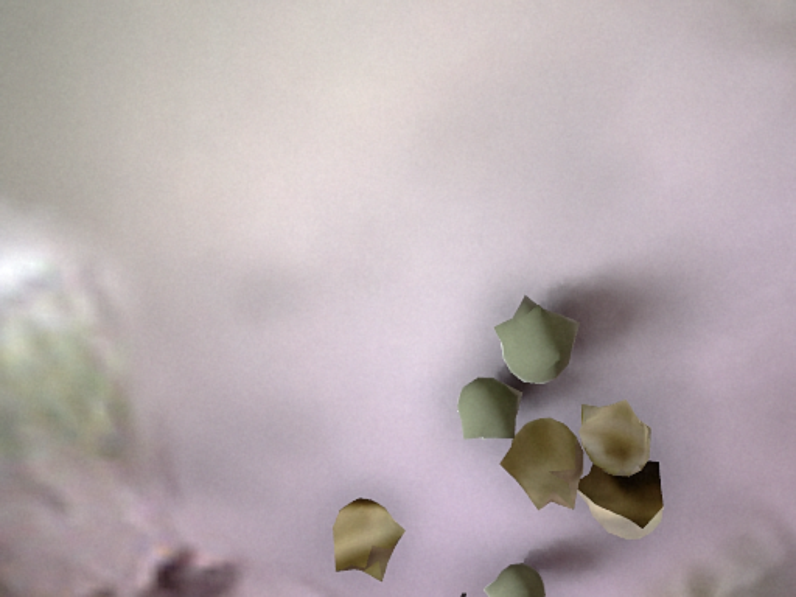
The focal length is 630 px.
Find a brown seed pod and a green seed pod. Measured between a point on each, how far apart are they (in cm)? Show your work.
Brown seed pod: at (372, 551), depth ≈ 11.9 cm
Green seed pod: at (526, 355), depth ≈ 10.5 cm
Difference across the image ≈ 4.6 cm
Depth difference = 11.9 − 10.5 = 1.4 cm
Total distance = √(difference across the image² + depth difference²) = √(4.6² + 1.4²) = 4.8 cm
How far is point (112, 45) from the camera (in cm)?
9.9
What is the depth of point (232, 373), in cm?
12.0
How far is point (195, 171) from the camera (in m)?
0.106
